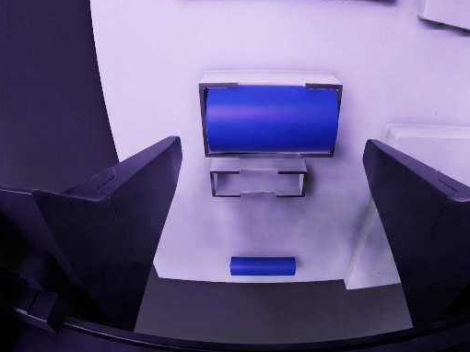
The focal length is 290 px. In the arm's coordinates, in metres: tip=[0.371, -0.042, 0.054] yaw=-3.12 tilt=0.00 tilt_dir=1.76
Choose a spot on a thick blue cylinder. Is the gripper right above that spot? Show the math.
Thick blue cylinder: at (311, 119)
Where the gripper would land: (273, 135)
Offset right in the picture ≈ 0.016 m
Offset up in the picture ≈ 0.008 m
Picture right, in the arm's axes = (cos(yaw), sin(yaw)) = (cos(-3.12), sin(-3.12)) = (-1.000, -0.022)
Picture up, in the arm's axes = (-sin(yaw), cos(yaw)) = (0.022, -1.000)
Move = offset right × picture right + offset up × picture up = 0.016 × (-1.000, -0.022) + 0.008 × (0.022, -1.000) = (-0.016, -0.008) m
Goal = tip + move = (0.371, -0.042) + (-0.016, -0.008) = (0.355, -0.050) m
Distance to move = √((-0.016)² + (-0.008)²) = 0.018 m
Lined up (within 0.02 m)? 0.018 < 0.02, so yes
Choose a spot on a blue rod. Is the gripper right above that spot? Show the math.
Blue rod: at (248, 264)
Where the gripper would land: (273, 135)
Offset right in the picture ≈ -0.012 m
Offset up in the picture ≈ -0.119 m
Picture right, in the arm's axes = (cos(yaw), sin(yaw)) = (cos(-3.12), sin(-3.12)) = (-1.000, -0.022)
Picture up, in the arm's axes = (-sin(yaw), cos(yaw)) = (0.022, -1.000)
Move = offset right × picture right + offset up × picture up = -0.012 × (-1.000, -0.022) + (-0.119) × (0.022, -1.000) = (0.009, 0.119) m
Goal = tip + move = (0.371, -0.042) + (0.009, 0.119) = (0.380, 0.077) m
Distance to move = √(0.009² + 0.119²) = 0.119 m
Lined up (within 0.02 m)? 0.119 ≥ 0.02, so no
